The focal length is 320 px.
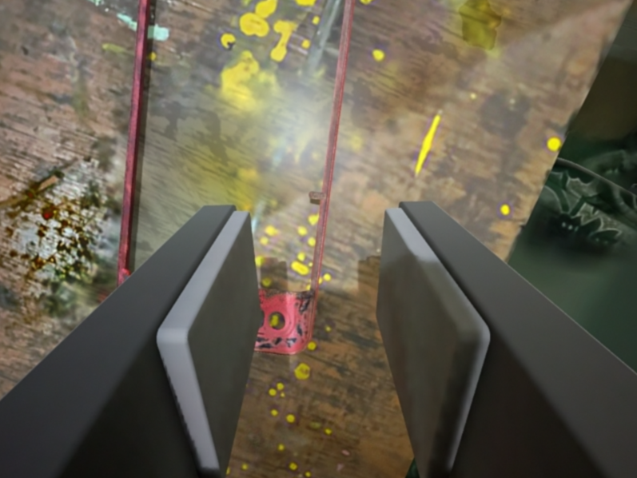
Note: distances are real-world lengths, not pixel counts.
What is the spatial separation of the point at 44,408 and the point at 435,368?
37 millimetres

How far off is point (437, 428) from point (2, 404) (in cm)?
4.1

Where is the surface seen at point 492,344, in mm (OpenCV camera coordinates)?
(16, 10, 31)

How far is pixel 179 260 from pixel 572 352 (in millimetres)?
43

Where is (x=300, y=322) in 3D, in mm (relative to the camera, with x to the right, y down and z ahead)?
(-7, 32, 118)

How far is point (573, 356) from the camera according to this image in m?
0.027

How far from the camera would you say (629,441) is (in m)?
0.021

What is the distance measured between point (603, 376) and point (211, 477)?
0.044 meters

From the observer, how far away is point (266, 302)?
117 millimetres

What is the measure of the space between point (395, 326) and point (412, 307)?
0.46 inches

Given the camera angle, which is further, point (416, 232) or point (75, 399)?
point (416, 232)

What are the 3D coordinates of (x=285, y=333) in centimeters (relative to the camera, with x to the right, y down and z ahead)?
(-1.3, 3.6, 11.8)

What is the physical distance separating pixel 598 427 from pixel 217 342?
0.121 feet

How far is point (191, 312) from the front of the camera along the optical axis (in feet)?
0.111

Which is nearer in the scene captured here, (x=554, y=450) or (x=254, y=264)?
(x=554, y=450)

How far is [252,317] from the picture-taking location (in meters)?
0.064

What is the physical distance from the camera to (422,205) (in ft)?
0.203

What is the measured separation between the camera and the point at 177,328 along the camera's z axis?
31mm

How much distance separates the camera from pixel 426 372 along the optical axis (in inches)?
1.59

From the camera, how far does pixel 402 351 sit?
2.03 inches
